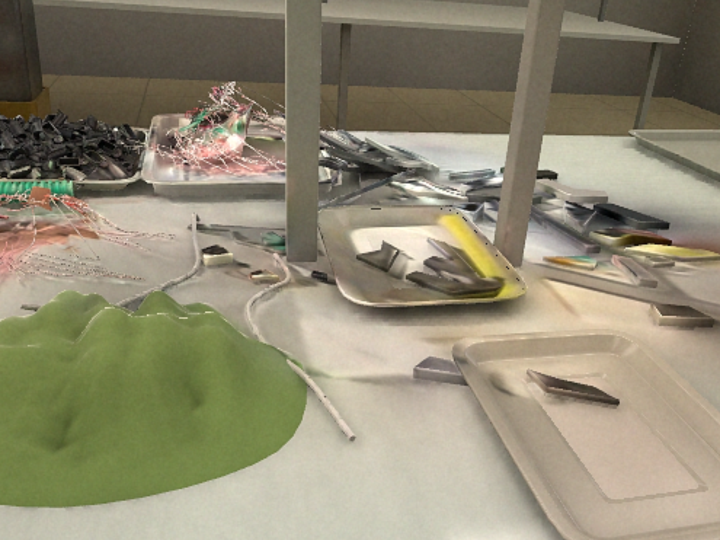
Distance (point (31, 300), the green bag located at (144, 406)) ... 243 mm
point (127, 284) / point (290, 428) distance ... 278 mm
point-to-point distance point (364, 371)–point (127, 476) ... 205 mm
range point (18, 418) to point (226, 334) ... 152 mm
estimated depth of the green bag located at (144, 406) ... 488 mm
point (127, 476) depth estimate ... 456 mm
point (364, 371) distance to camera ... 588 mm
point (290, 428) depth estimate ... 514 mm
